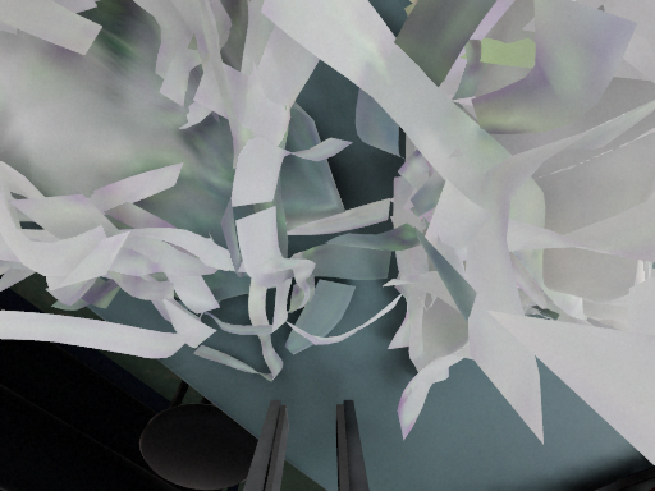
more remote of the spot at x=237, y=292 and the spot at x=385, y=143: The spot at x=237, y=292.
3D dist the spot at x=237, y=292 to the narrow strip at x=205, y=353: 53 millimeters.
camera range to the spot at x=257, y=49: 66 millimeters.
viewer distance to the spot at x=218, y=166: 94 millimeters.
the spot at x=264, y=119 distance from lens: 70 millimeters.
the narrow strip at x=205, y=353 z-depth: 142 millimeters.
